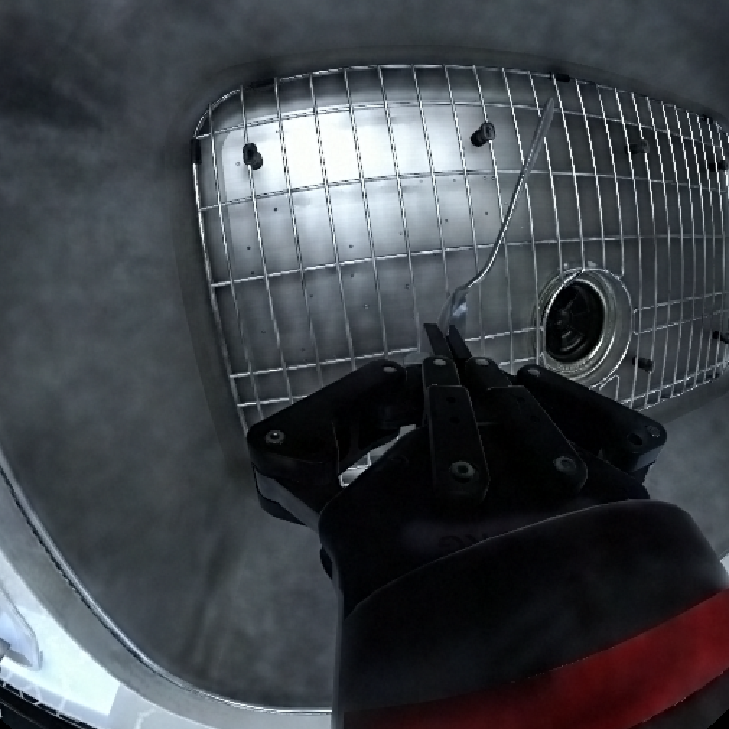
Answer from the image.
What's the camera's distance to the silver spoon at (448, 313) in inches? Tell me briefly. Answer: 6.0 in.
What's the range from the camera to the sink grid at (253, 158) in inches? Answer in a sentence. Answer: The sink grid at (253, 158) sits about 8.8 in away.
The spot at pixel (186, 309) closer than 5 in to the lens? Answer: No
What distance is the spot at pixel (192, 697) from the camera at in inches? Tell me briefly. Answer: Around 5.0 in.
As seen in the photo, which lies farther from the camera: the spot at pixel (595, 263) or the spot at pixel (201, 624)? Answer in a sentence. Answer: The spot at pixel (595, 263) is deeper.
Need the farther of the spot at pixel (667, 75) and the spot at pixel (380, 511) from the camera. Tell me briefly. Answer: the spot at pixel (667, 75)
